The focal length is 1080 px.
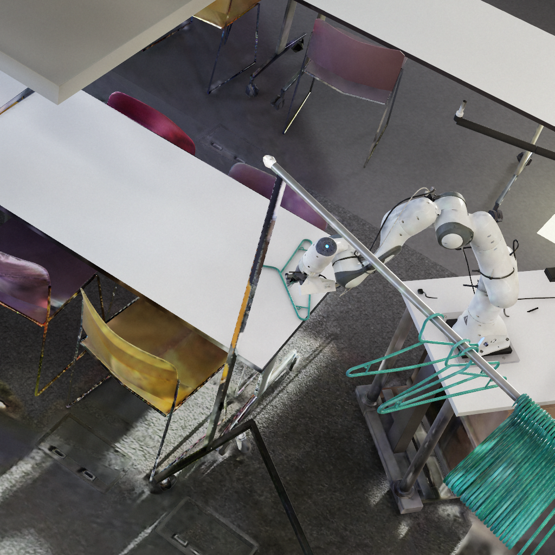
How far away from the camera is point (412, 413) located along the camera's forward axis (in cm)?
424.4

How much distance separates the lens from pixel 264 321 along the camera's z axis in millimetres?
3887

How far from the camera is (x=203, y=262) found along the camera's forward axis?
4.022 m

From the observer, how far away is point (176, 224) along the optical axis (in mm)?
4125

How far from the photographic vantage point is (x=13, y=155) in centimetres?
419.5

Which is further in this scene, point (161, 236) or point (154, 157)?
point (154, 157)

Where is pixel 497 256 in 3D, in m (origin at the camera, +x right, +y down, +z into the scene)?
(0.734, -0.070, 3.614)

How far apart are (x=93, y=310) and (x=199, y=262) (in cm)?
47.5

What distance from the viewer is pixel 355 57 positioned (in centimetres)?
526.8

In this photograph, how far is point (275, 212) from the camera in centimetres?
323.5

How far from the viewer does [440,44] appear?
17.583ft

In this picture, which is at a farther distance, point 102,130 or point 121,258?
point 102,130

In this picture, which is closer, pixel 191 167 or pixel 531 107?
pixel 191 167

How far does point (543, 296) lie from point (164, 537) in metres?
1.736

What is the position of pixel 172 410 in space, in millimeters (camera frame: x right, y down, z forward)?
(-378, 477, 3874)

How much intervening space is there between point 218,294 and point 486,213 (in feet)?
3.321

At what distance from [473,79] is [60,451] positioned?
2.619 metres
